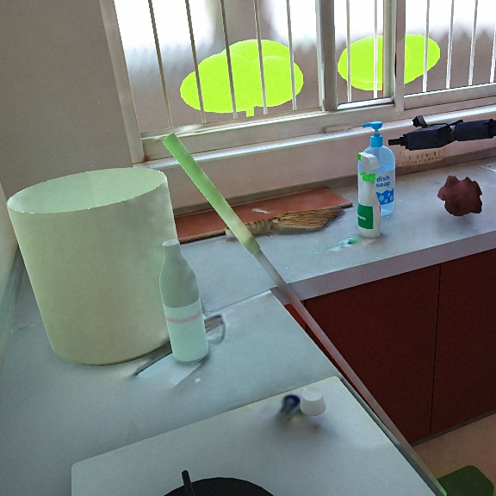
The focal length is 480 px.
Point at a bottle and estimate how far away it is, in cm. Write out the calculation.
Position in the image: (176, 271)
Opposite edges: (162, 304), (199, 298)
Size in the image = sqrt((199 - 162)^2 + (304 - 298)^2) = 37 px
Physical size ≈ 6.2 cm
Depth = focal length * physical size / size in the image = 480 * 6.2 / 37 = 80.4 cm
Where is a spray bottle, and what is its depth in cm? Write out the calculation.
Position in the image: (368, 223)
Opposite edges: (369, 154), (369, 238)
Size in the image = 238 - 154 = 84 px
Physical size ≈ 22.5 cm
Depth = focal length * physical size / size in the image = 480 * 22.5 / 84 = 128.6 cm
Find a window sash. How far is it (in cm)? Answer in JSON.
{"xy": [467, 94], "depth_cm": 196.5}
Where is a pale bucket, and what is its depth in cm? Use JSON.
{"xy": [108, 221], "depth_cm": 76.8}
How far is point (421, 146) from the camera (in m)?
1.22
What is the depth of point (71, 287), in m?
0.80
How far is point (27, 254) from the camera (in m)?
0.81
